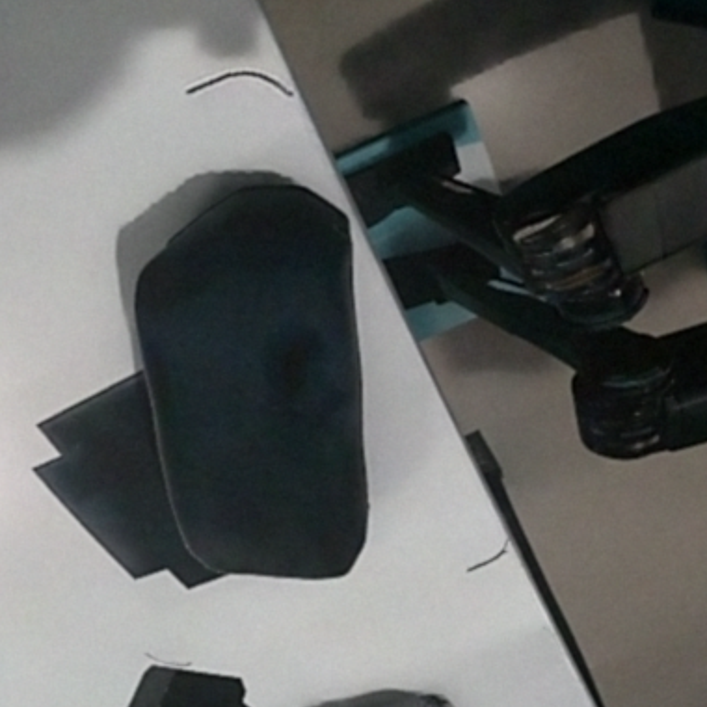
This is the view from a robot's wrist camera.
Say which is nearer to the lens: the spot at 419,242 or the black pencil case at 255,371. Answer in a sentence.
Between the spot at 419,242 and the black pencil case at 255,371, the lens is nearest to the black pencil case at 255,371.
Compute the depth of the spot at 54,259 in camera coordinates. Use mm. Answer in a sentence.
The camera is separated from the spot at 54,259 by 311mm.
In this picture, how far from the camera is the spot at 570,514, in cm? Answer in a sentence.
Looking through the camera, the spot at 570,514 is about 145.5cm away.
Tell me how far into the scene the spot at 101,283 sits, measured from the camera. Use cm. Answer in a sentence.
The spot at 101,283 appears at a camera distance of 31.8cm.
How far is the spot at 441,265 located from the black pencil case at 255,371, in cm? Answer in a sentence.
A string stretched from the spot at 441,265 to the black pencil case at 255,371 would measure 80.6cm.
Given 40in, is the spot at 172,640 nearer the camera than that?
Yep
